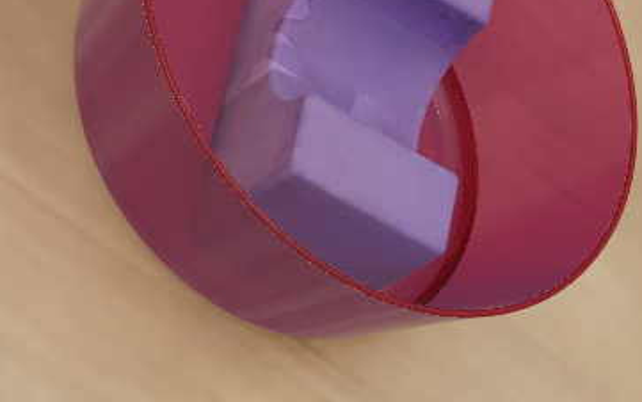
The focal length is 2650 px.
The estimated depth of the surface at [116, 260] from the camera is 20 inches.
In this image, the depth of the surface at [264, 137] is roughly 20 inches.
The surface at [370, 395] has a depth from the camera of 21 inches.
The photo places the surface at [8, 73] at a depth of 20 inches.
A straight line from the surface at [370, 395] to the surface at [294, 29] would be 3 inches long.
